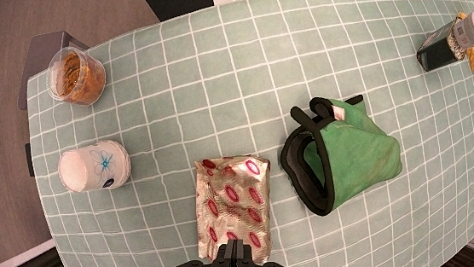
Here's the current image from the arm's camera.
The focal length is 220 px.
For the fingertips to be even with the small jar at (463,41), the arm must advance 1.2in.
The clear jar at (89,89) sits 10.8in from the camera.
The lateral shift required before the jaws line up with the dark green tin at (431,60) is 13.2in right.
The Euclidean distance from the gripper fingertips to the green cloth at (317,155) is 7.1in.
For the fingertips to be even with the dark green tin at (431,60), the arm must advance 3.9in.
In the tool frame, the point at (205,16) is offset from the fingertips by 2.1in left, 11.1in up and 4.9in forward.
